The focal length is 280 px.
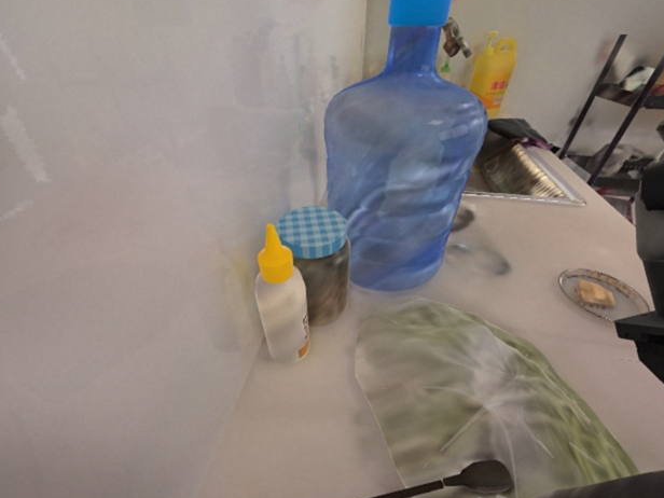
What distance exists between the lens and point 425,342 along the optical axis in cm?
27.7

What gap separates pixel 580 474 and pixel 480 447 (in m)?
0.066

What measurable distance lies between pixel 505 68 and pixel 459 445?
1.238 m

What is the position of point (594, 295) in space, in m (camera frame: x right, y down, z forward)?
(0.358, 0.065, 0.394)

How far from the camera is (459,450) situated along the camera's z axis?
215 millimetres

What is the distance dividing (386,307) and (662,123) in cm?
31.6

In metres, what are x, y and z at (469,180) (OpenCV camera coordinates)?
(0.480, -0.238, 1.006)

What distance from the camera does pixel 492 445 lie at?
21.3cm

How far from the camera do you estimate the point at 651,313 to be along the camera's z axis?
0.245 meters

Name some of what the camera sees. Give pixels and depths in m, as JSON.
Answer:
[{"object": "white sauce bottle", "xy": [292, 332], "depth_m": 0.283}, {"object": "yellow jug", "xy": [495, 79], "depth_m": 1.034}, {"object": "black power cord", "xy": [476, 475], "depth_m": 0.196}, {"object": "small dish", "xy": [631, 298], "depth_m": 0.398}, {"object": "dark cloth", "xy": [514, 126], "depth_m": 0.949}, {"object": "blue water jug", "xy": [420, 158], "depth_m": 0.272}]

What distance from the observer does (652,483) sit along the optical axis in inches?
4.11

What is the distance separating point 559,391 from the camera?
0.249m

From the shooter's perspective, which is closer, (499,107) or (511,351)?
(511,351)

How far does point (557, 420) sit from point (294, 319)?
8.93 inches

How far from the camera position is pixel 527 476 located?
20.4cm

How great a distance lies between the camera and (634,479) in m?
0.113

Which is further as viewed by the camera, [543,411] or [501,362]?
[501,362]

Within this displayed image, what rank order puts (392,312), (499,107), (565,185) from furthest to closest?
1. (499,107)
2. (565,185)
3. (392,312)
